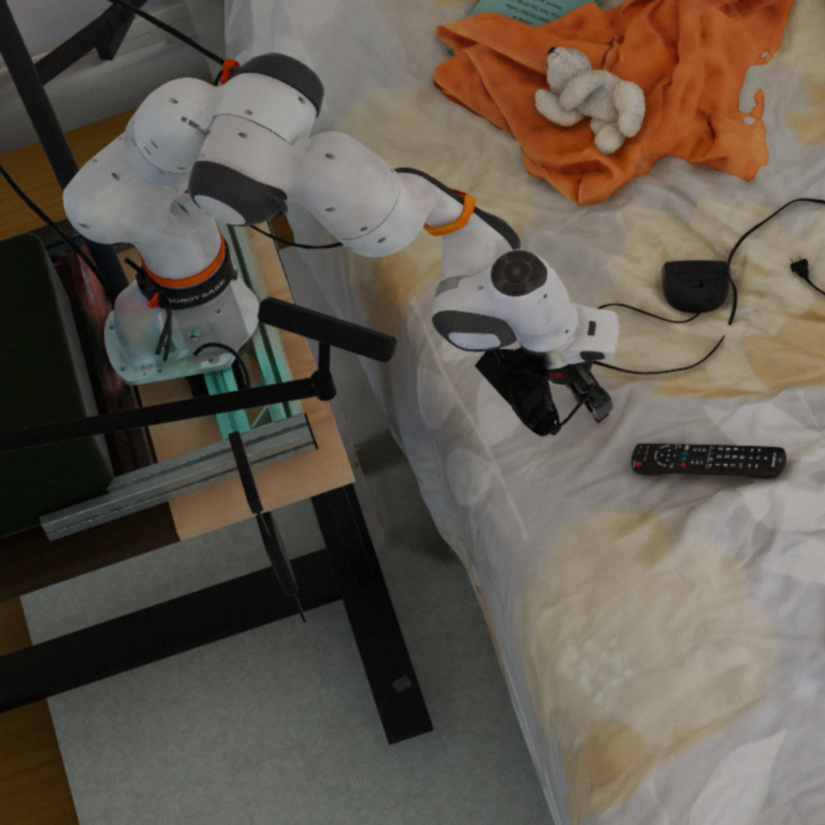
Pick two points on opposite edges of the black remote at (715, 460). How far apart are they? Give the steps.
Actual span ≈ 21.0 cm
Edge pixels: (631, 458), (786, 463)
Span in pixels = √((786 − 631)² + (463 − 458)²) = 155 px
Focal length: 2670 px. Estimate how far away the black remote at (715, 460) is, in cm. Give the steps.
Distance = focal length × actual span ÷ span in pixels = 2670 × 21.0 ÷ 155 = 361.7 cm
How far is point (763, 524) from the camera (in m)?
3.542
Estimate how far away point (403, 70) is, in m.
4.094
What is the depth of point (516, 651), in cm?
363.4
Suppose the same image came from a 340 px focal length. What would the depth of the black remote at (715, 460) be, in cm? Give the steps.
Distance = focal length × actual span ÷ span in pixels = 340 × 21.0 ÷ 155 = 46.1 cm
